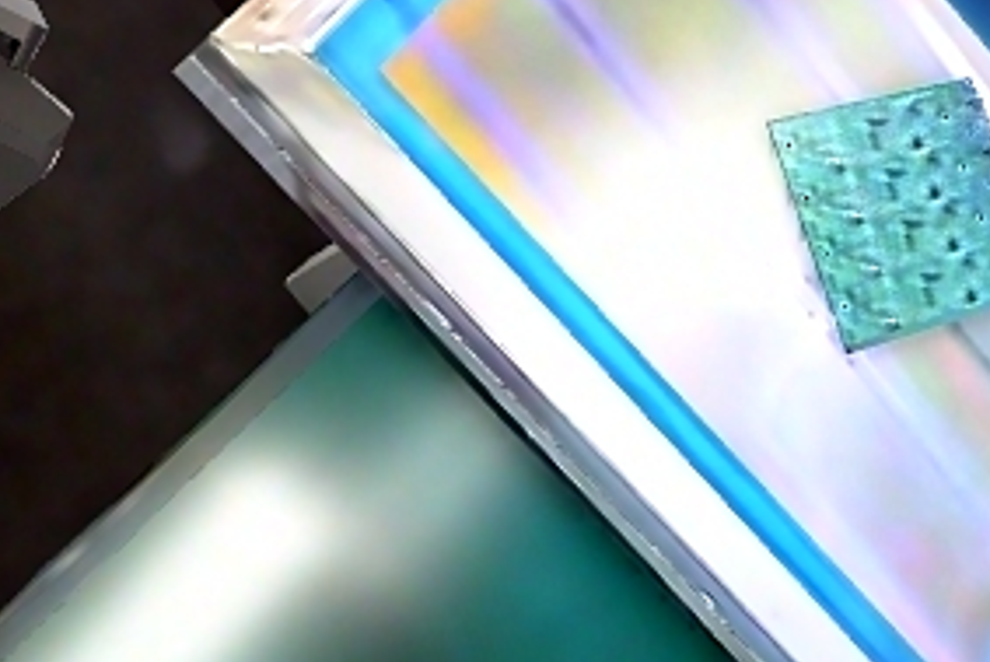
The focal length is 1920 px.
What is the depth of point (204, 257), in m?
1.616
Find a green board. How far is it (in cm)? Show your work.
Position in the image: (886, 155)
Endpoints: (871, 98), (948, 321)
Size in the image = sqrt((948 - 871)**2 + (321 - 98)**2) = 236 px
Actual size ~ 11.9 cm
Distance = focal length * actual size / size in the image = 1920 * 11.9 / 236 = 96.8 cm
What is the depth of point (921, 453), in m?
0.933
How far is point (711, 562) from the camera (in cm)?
82.9
